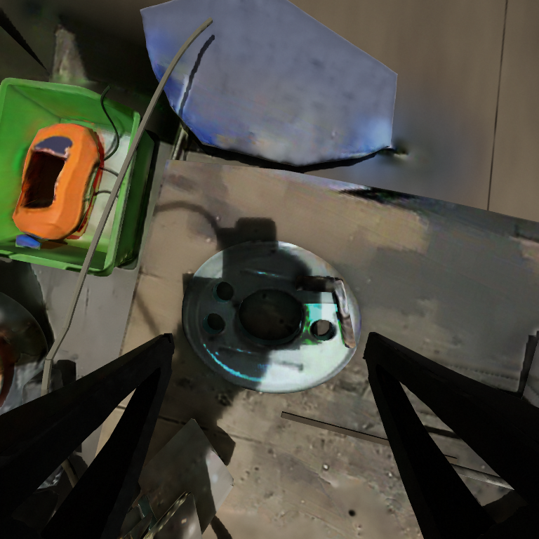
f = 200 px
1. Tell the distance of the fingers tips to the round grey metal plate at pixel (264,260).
134 mm
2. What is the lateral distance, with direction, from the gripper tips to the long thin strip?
right: 117 mm
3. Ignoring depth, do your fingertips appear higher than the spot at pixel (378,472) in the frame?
yes
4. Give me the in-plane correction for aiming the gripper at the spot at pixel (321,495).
right: 60 mm, down: 265 mm
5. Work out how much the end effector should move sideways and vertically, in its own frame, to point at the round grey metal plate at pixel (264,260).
left: 3 mm, down: 14 mm
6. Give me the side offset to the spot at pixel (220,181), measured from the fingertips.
left: 54 mm
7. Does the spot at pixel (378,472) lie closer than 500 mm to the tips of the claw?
yes
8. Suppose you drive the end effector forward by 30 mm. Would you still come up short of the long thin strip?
yes
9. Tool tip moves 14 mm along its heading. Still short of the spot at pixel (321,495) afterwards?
yes
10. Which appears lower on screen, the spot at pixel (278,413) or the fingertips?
the spot at pixel (278,413)
